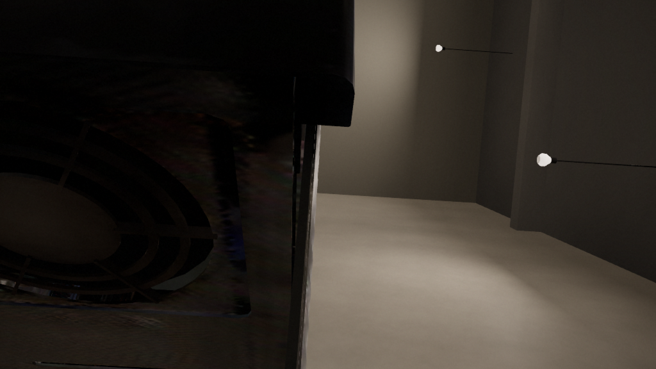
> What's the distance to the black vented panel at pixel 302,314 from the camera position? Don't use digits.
seven centimetres
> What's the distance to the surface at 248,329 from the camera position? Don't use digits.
sixteen centimetres
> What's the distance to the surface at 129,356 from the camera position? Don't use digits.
eighteen centimetres
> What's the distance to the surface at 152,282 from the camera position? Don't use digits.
fourteen centimetres
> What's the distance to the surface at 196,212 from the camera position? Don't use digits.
thirteen centimetres
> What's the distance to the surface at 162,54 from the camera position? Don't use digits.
eight centimetres
